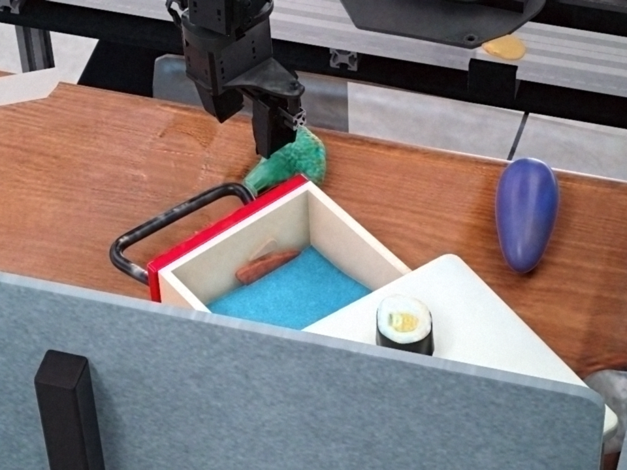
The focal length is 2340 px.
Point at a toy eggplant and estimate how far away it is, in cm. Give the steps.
Pixel: (518, 230)
Opposite edges: (495, 215), (556, 215)
Size in the image = 556 - 495 = 61 px
Real size ≈ 3.7 cm
Distance = focal length * real size / size in the image = 2340 * 3.7 / 61 = 141.9 cm
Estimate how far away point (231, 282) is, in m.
1.38
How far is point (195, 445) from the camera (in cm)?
111.4
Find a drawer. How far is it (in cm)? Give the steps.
Pixel: (206, 267)
Opposite edges: (111, 261), (364, 228)
Size in the image = sqrt((364 - 111)^2 + (261 - 228)^2) = 255 px
Real size ≈ 15.8 cm
Distance = focal length * real size / size in the image = 2340 * 15.8 / 255 = 145.0 cm
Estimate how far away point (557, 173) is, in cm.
148.5
